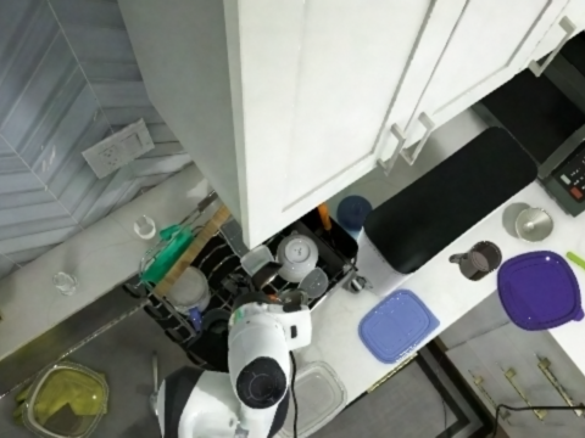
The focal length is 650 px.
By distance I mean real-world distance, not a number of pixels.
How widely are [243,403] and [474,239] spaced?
0.795 metres

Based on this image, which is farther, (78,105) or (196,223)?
(196,223)

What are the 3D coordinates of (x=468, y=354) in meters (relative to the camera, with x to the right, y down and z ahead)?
(0.550, 0.424, 1.993)

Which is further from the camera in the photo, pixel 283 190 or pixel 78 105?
pixel 78 105

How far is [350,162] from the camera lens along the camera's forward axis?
1002 millimetres

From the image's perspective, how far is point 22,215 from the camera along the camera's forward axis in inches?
48.03

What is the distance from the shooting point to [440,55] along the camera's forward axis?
814 mm

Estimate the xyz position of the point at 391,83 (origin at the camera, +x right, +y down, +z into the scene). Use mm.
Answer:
(125, -171, 806)

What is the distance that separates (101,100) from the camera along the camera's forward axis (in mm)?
1066

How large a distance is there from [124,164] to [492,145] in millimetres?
729

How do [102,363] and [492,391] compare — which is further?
[492,391]

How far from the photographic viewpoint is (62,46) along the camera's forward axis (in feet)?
2.970

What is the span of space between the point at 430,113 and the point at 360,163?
140 millimetres

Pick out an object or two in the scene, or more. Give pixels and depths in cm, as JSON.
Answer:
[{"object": "large rectangular container", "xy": [435, 201], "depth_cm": 121.4}, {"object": "white cabinet door", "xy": [456, 83], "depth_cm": 99.0}, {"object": "purple lid", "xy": [538, 301], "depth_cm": 142.5}, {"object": "drawer", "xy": [460, 353], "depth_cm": 205.4}, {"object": "square tub", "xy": [65, 404], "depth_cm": 152.6}]

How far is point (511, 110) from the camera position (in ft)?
4.728

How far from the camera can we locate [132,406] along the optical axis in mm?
1545

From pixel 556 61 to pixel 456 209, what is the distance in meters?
0.368

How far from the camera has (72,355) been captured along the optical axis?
1.572 metres
